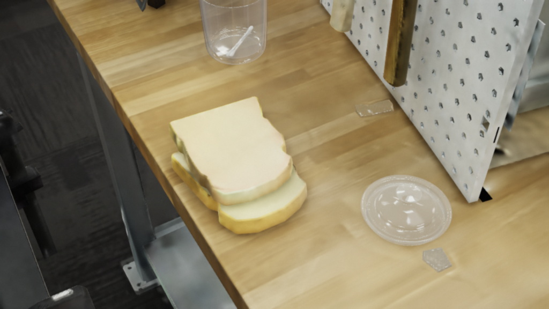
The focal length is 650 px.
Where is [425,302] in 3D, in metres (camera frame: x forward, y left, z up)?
(0.608, -0.141, -0.138)

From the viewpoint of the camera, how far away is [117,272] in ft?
5.02

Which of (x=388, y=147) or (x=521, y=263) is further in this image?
(x=388, y=147)

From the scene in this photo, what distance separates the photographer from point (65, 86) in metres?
2.03

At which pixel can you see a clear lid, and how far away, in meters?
(407, 204), 0.663 meters

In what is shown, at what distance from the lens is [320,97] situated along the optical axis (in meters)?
0.82

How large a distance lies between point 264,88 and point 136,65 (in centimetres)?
18.0

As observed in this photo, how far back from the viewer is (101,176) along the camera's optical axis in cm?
175.4

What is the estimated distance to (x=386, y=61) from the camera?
71.9cm

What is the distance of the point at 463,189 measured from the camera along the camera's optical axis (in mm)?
695

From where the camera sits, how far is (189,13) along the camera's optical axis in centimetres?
96.4

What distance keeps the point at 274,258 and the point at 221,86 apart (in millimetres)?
282

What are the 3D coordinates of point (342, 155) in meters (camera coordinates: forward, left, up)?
(0.748, -0.078, -0.001)

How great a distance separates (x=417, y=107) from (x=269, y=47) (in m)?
0.24

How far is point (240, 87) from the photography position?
83.9 cm

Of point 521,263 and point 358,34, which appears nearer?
point 521,263

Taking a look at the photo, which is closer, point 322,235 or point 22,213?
point 322,235

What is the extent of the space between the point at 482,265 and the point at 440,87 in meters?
0.19
